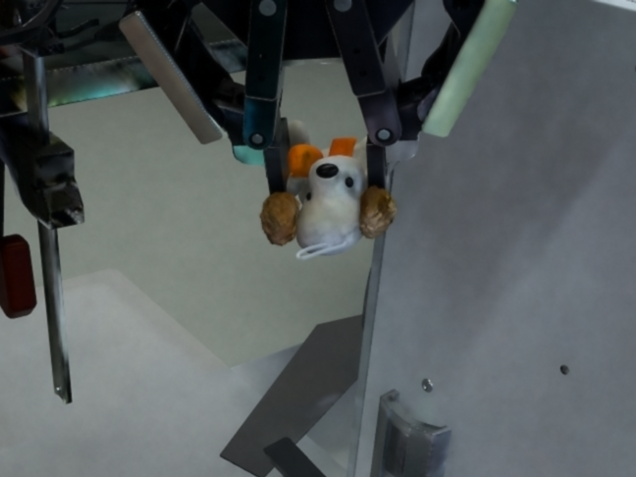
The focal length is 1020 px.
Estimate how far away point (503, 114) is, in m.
0.49
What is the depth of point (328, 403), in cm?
159.0
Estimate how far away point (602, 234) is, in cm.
46.0
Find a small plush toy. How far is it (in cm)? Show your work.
Position in the image: (340, 174)
Edge pixels: (286, 182), (395, 218)
Size in pixels = sqrt((395 - 286)^2 + (218 - 182)^2) = 115 px
True size ≈ 4.6 cm
Depth = focal length * true size / size in pixels = 1020 * 4.6 / 115 = 40.8 cm
